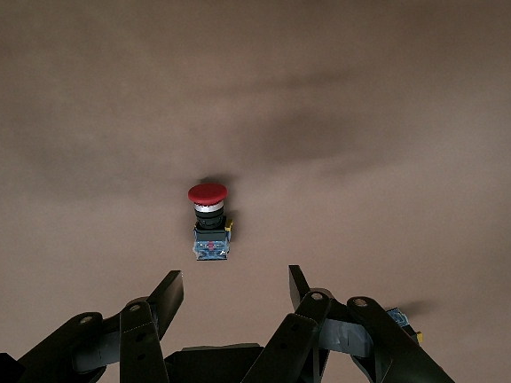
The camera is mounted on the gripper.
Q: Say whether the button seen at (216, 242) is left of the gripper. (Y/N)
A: Y
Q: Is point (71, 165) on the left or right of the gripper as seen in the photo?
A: left
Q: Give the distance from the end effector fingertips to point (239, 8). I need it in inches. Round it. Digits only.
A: 8
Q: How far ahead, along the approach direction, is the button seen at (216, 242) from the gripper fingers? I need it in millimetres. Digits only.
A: 66
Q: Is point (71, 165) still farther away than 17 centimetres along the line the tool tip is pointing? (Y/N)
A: N
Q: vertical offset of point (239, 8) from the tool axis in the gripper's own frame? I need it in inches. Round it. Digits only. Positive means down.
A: -8
